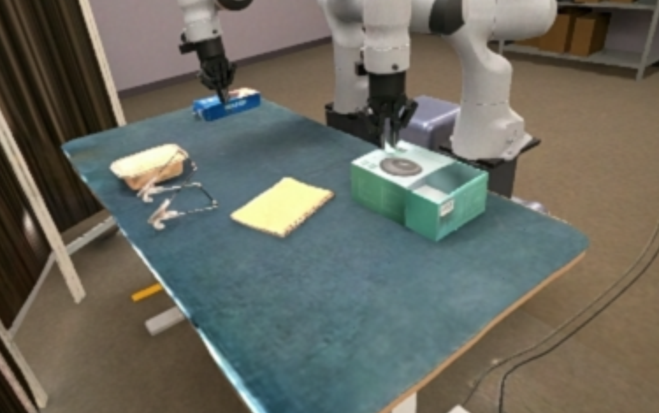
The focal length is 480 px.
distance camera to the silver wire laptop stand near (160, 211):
40.5 inches
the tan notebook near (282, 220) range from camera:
40.6 inches
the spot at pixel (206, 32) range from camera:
47.7 inches
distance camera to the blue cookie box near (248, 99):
66.0 inches
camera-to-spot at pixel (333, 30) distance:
58.2 inches
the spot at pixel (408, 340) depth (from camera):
28.8 inches
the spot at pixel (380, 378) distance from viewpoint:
26.5 inches
